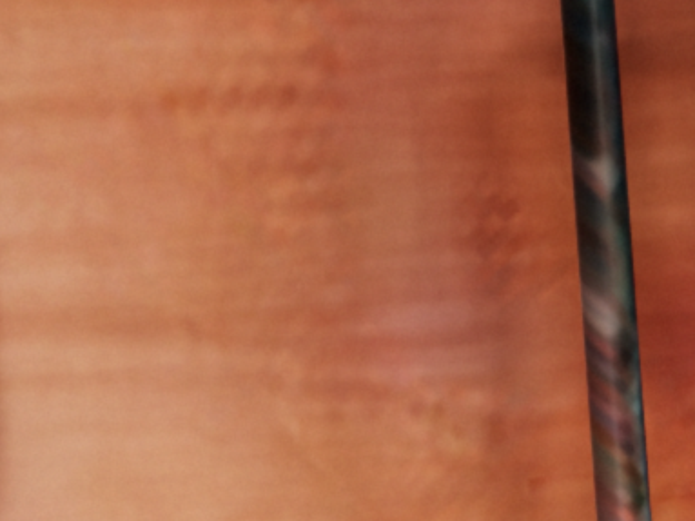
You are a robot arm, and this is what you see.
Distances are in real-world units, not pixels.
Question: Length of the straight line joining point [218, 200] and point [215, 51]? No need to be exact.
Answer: 2 centimeters

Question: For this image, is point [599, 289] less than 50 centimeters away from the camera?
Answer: Yes

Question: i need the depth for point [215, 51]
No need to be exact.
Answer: 27 centimeters

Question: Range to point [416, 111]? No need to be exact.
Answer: 27 centimeters

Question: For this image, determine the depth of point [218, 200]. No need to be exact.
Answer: 27 centimeters

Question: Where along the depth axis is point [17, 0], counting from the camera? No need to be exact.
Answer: 27 centimeters

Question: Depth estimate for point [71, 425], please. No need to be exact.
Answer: 26 centimeters

